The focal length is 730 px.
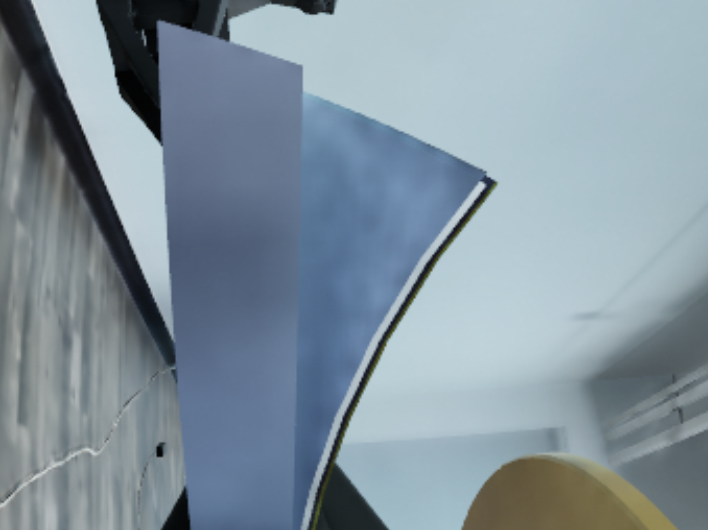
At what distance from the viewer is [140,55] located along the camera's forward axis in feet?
1.110

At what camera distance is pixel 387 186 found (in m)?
0.070

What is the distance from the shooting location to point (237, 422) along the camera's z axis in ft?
0.193

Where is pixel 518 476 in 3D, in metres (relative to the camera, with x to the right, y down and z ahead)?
(0.107, 0.133, 0.445)

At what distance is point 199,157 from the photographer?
5.3 centimetres

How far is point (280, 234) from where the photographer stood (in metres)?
0.055

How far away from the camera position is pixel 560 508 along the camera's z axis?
0.375 meters

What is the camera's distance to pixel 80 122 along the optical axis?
5.798 ft

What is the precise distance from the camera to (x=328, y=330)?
0.226 ft

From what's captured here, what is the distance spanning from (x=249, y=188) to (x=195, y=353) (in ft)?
0.046

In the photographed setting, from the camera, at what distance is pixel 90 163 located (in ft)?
6.350

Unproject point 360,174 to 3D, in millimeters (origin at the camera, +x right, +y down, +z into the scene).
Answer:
(1, -10, 77)

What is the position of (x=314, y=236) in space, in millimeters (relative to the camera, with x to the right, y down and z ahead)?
(-5, -3, 84)
